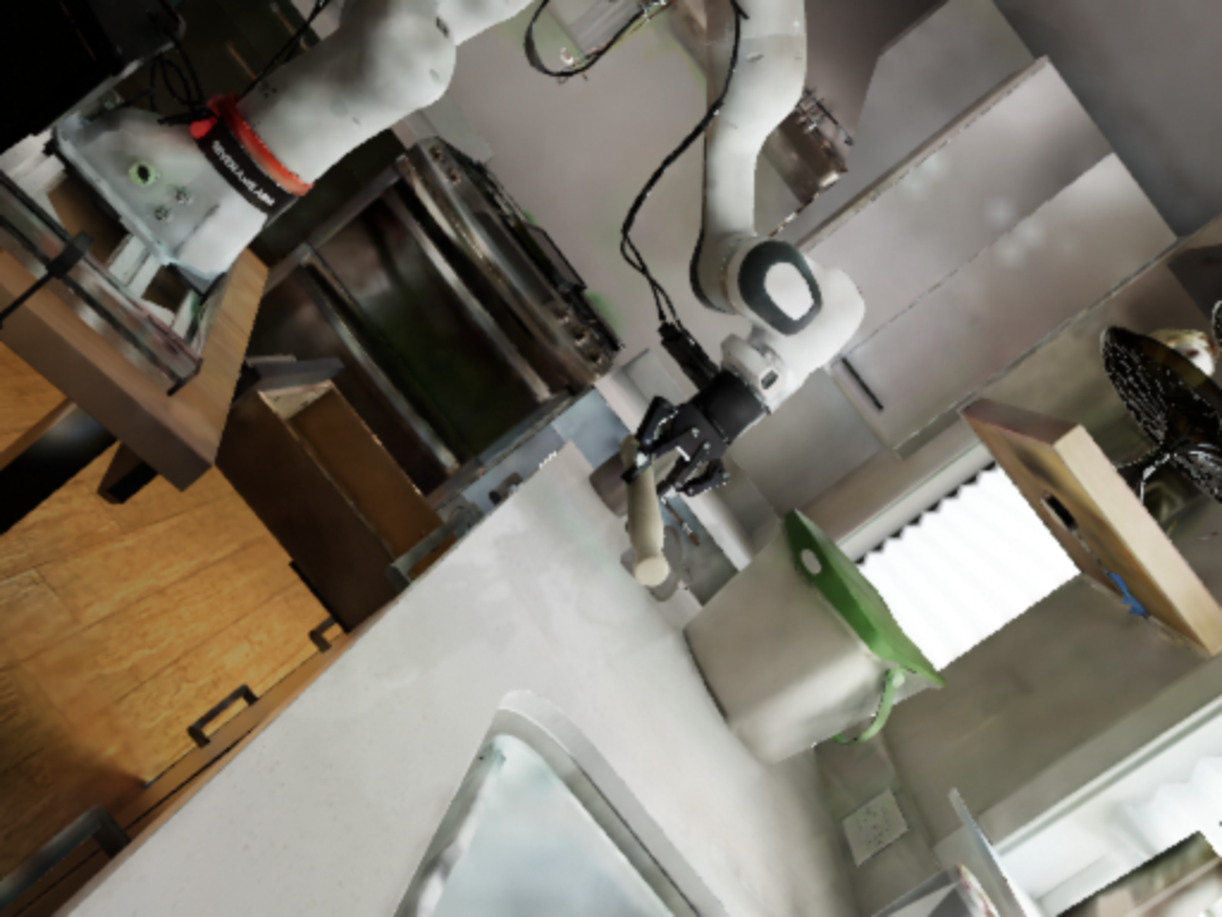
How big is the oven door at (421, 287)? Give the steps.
True size ≈ 73.6 cm
Opposite edges: (351, 198), (533, 429)
Apparent size = √((533 - 351)² + (429 - 198)²) = 294 px
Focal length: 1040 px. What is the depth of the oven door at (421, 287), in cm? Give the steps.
Distance from the camera = focal length · true size / apparent size = 1040 · 73.6 / 294 = 260.4 cm
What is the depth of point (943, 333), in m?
2.949
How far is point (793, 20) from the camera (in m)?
1.106
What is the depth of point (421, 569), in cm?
159.2
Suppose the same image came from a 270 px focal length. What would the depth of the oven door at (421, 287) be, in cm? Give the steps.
Distance from the camera = focal length · true size / apparent size = 270 · 73.6 / 294 = 67.6 cm
